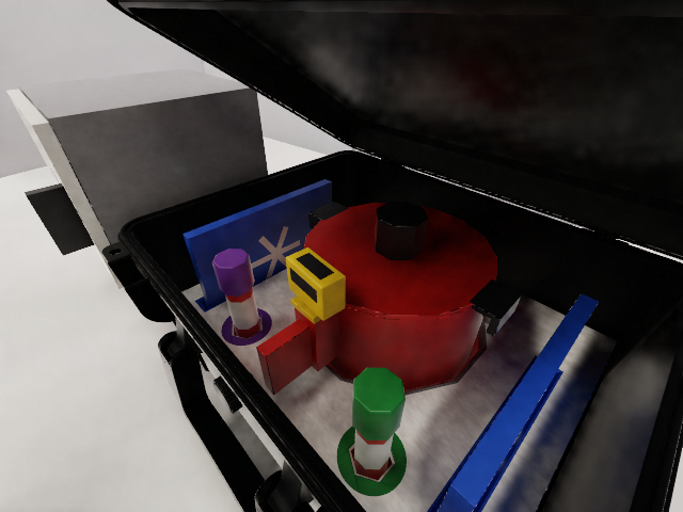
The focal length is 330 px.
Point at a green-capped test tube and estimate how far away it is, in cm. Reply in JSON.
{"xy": [374, 425], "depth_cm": 12.3}
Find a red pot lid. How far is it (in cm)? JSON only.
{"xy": [453, 265], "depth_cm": 18.9}
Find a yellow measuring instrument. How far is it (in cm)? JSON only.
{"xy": [314, 284], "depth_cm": 14.6}
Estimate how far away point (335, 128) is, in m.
0.301
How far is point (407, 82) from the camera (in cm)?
17.6
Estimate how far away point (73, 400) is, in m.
0.228
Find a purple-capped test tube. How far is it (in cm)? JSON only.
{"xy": [239, 301], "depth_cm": 20.0}
